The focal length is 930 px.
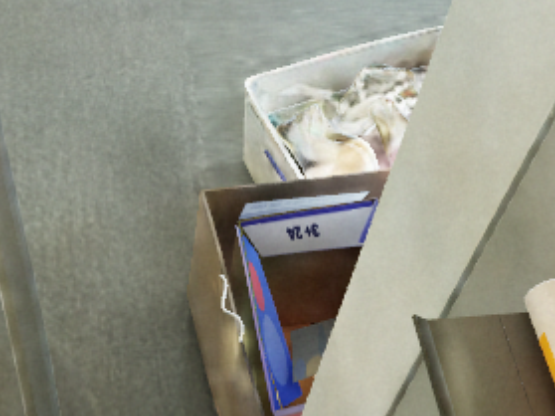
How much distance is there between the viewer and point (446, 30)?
46.2cm

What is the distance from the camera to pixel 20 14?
164.6cm

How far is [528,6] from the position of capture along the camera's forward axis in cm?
38.3

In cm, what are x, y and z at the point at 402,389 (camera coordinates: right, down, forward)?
(7.4, 10.8, 55.5)

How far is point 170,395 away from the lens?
1236 mm

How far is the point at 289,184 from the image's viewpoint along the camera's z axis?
1.155 metres

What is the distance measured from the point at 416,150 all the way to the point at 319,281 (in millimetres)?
751

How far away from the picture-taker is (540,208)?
37.5 centimetres

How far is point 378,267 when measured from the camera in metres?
0.581

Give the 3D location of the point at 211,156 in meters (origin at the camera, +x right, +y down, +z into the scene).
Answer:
(-0.106, -0.083, 1.503)

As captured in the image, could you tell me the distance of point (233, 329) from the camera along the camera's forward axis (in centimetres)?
104.0

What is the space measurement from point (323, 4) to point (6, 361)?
35.58 inches

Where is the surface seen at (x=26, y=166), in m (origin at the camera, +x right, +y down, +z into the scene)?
(-0.393, -0.066, 1.442)

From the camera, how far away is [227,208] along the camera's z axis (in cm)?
116.8

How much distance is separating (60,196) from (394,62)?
57.2cm
